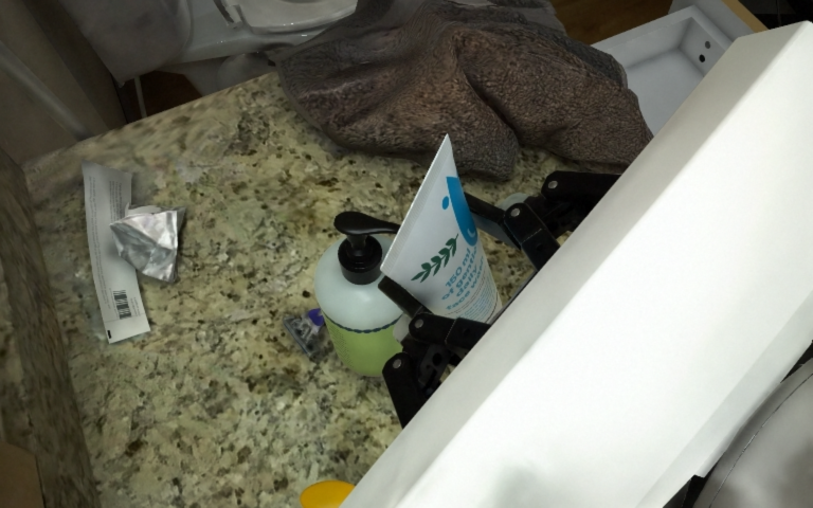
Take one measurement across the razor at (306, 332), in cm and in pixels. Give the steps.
Real size: about 3.4 cm
Opposite edges: (301, 314), (313, 355)
Apparent size = sqrt((313 - 301)^2 + (355 - 314)^2) = 43 px
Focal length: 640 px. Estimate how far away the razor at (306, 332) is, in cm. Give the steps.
Distance = focal length * real size / apparent size = 640 * 3.4 / 43 = 50.6 cm
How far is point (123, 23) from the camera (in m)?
1.081
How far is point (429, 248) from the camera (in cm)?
25.6
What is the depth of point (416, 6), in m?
0.609
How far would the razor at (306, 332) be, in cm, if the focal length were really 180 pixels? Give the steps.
Distance = focal length * real size / apparent size = 180 * 3.4 / 43 = 14.2 cm
